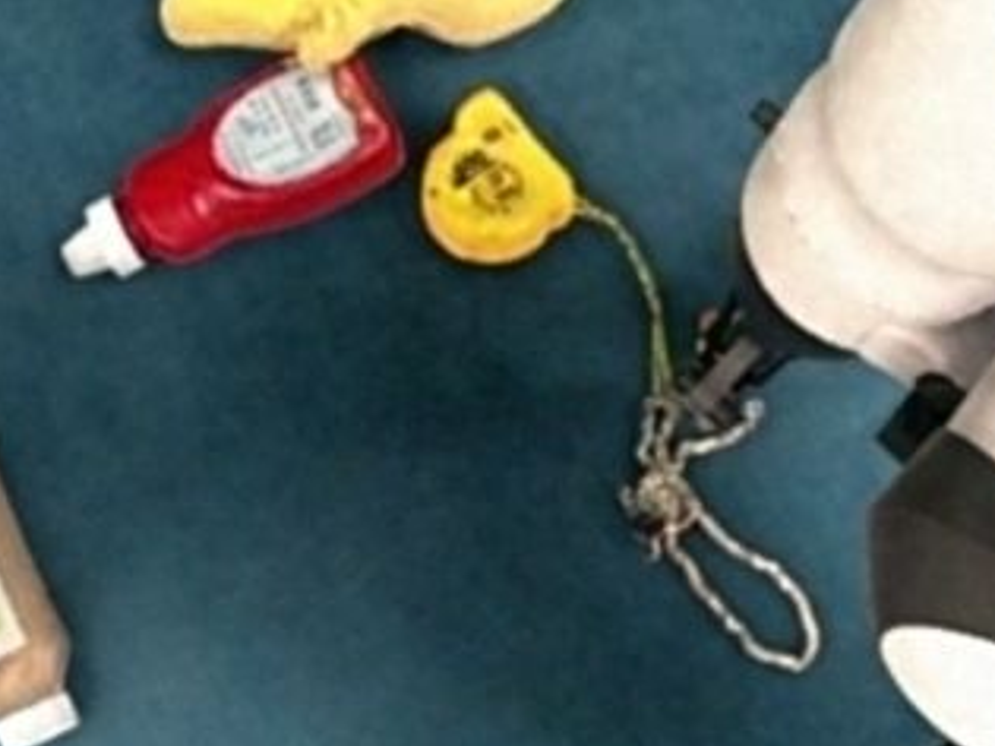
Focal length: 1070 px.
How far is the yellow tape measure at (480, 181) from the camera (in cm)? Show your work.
True span ≈ 6.9 cm
Edges: (445, 140), (536, 247)
Span in pixels = √((536 − 445)² + (247 − 140)²) = 140 px
Depth = focal length × true span / span in pixels = 1070 × 6.9 / 140 = 52.7 cm
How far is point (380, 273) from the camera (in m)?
0.53
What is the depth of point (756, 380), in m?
0.45
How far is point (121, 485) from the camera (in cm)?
50.7
